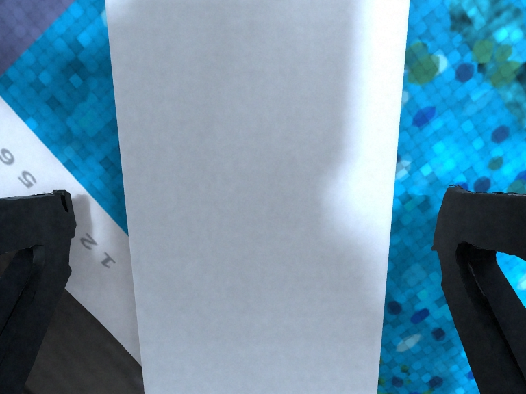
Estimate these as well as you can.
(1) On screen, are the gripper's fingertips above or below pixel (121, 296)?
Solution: above
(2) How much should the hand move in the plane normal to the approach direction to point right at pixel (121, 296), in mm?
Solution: 37 mm to the left; 29 mm down
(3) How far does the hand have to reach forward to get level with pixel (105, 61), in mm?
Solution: roughly 19 mm
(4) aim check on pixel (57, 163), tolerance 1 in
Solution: nope
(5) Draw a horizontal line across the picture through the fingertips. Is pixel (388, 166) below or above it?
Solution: above
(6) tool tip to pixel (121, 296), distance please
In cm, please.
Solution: roughly 4.8 cm
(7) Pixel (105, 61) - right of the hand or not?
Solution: nope
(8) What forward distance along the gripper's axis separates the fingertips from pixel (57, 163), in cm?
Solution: roughly 1.4 cm
